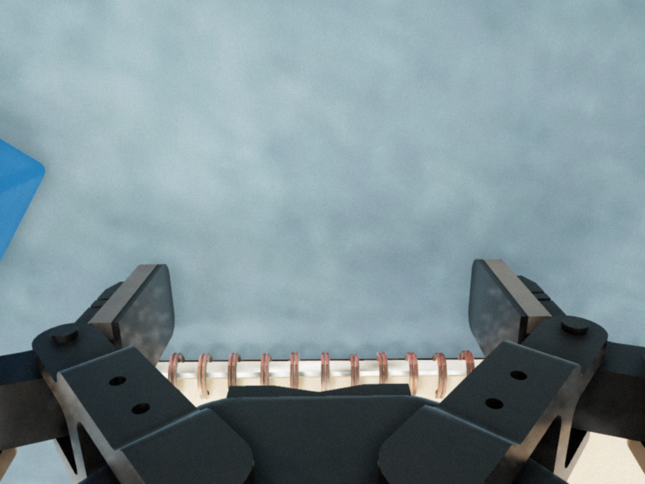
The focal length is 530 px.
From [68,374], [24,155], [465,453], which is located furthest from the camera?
[24,155]

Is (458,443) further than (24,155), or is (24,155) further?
(24,155)

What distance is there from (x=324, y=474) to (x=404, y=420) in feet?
0.053

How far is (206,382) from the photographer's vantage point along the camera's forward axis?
0.151 m

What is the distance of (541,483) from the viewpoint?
68 mm

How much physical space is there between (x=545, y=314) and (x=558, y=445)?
3.4 cm

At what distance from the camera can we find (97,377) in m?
0.082

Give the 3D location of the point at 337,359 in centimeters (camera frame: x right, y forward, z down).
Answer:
(0.5, 15.7, 3.5)

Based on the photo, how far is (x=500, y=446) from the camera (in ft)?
0.206

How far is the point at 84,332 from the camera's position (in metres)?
0.106

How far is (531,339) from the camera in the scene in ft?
0.329

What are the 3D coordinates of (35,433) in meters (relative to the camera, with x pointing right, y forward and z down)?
(-0.056, 0.103, 0.037)

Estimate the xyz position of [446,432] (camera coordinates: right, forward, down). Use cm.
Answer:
(1.5, 6.5, 2.4)

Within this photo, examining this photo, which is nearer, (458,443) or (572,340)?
(458,443)

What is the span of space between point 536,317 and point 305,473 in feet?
0.212

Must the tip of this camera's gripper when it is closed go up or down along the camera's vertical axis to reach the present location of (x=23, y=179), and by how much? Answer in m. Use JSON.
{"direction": "up", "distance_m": 0.028}

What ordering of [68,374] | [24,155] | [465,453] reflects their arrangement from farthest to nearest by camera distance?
[24,155] → [68,374] → [465,453]

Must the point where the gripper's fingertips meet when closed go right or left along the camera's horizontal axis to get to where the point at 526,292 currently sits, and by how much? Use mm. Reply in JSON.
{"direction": "right", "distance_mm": 48}

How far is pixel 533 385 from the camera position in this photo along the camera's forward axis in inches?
3.07

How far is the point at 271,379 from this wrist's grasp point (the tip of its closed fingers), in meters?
0.031

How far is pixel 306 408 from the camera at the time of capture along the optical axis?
8.3 cm

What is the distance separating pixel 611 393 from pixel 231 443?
0.075m

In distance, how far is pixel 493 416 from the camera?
0.072 m

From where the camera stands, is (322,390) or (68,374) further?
(322,390)

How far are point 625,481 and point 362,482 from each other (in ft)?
0.450

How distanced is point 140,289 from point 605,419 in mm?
105

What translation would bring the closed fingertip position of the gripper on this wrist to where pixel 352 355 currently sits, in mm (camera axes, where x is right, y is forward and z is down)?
(9, -4, 20)
